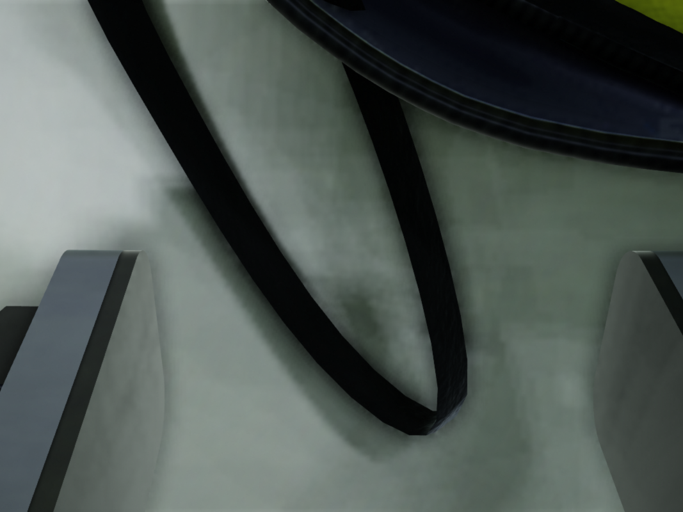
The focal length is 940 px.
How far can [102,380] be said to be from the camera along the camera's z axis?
6.9 centimetres

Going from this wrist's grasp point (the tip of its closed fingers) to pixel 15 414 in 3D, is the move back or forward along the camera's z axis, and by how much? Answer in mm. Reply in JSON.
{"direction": "back", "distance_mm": 23}

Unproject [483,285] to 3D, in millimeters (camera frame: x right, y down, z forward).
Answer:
(17, 4, 111)

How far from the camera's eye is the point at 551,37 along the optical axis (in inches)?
3.92

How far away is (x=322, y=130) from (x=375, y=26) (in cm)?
2.3

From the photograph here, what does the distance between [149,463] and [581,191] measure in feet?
0.187

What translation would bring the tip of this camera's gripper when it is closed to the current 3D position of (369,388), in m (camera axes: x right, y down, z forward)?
(-0.001, 0.005, 0.019)

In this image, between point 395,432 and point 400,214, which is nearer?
point 400,214

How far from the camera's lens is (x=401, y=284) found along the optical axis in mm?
110

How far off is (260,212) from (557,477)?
0.050m

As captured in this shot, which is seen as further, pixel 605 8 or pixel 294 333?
pixel 294 333

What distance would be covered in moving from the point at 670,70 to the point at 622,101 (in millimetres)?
16

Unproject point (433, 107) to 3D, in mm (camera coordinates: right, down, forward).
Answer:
(7, -12, 74)

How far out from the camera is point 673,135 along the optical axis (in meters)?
0.077

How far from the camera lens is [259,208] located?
10.7 centimetres

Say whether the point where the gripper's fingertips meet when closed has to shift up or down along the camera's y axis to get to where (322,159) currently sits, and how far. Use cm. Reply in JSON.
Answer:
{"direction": "up", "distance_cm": 2.1}

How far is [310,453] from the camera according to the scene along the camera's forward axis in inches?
4.52

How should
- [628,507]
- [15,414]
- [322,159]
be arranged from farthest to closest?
[322,159], [628,507], [15,414]

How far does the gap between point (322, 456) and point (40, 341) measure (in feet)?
0.170

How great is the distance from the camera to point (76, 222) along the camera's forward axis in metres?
0.106

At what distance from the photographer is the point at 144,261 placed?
84 millimetres

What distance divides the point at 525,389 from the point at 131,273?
0.182ft

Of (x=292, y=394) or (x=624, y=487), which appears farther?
(x=292, y=394)

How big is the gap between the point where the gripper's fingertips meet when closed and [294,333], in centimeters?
1.9

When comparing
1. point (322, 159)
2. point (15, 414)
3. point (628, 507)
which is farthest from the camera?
point (322, 159)

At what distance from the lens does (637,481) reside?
0.272ft

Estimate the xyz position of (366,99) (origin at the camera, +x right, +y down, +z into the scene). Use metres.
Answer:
(0.002, -0.014, 0.085)
